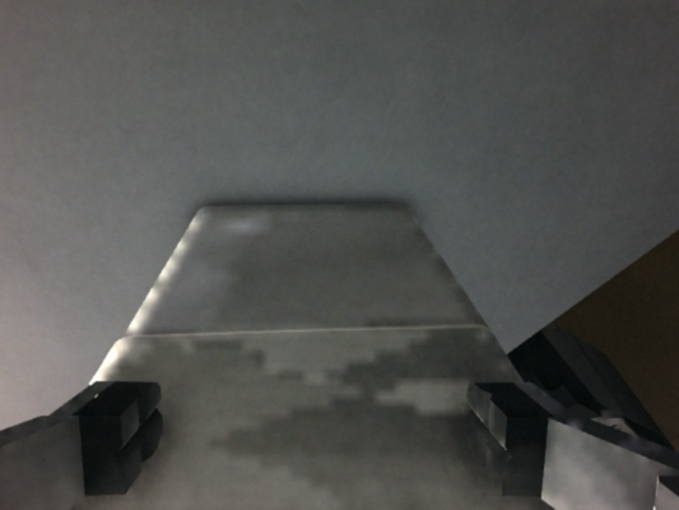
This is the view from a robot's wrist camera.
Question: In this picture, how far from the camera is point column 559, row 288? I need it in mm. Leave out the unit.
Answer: 290

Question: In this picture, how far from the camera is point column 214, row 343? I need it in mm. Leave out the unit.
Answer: 116

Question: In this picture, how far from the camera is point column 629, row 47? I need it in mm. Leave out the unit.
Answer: 194

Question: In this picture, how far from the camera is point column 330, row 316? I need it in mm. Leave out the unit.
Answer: 132

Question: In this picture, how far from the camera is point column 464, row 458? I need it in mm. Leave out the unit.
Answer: 89

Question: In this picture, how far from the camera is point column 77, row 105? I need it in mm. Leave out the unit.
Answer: 177

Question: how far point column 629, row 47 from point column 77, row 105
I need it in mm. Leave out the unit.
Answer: 308

